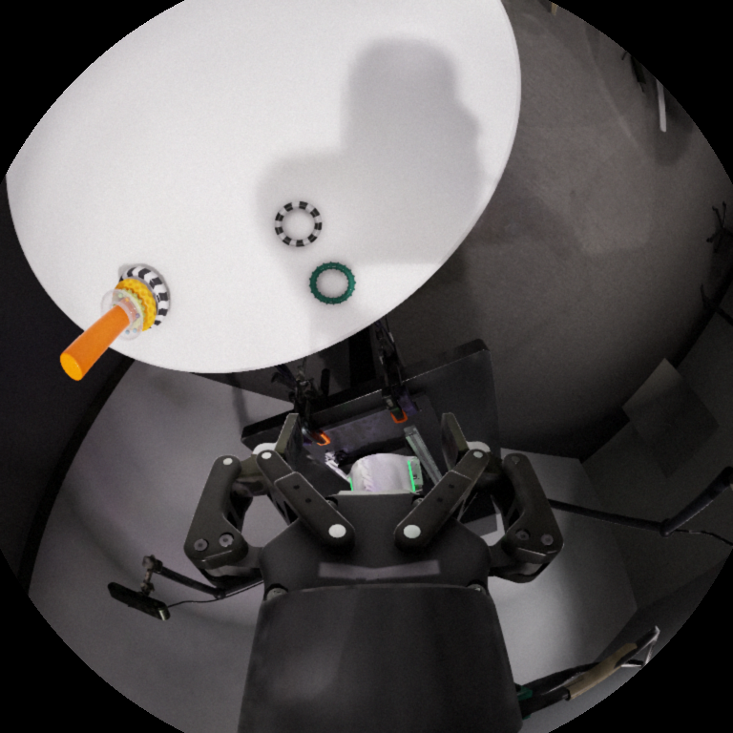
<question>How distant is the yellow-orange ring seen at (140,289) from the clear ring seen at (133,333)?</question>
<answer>around 63 millimeters</answer>
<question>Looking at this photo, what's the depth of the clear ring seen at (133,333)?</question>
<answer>around 301 millimeters</answer>
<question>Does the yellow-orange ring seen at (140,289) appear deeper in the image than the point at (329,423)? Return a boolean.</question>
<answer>false</answer>
